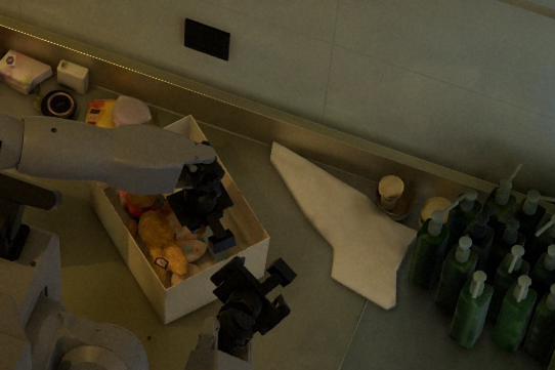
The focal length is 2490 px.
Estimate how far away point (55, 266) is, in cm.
383.8
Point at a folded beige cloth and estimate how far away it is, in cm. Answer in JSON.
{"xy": [376, 240], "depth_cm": 459.1}
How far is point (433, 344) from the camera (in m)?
4.535
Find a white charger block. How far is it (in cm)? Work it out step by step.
Location: (67, 76)
Opposite edges: (57, 71), (87, 82)
Span in pixels = sqrt((87 - 57)**2 + (82 - 71)**2) = 32 px
Real span ~ 6.1 cm
Distance = focal length * real span / span in pixels = 2490 * 6.1 / 32 = 474.7 cm
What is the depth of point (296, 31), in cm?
439.3
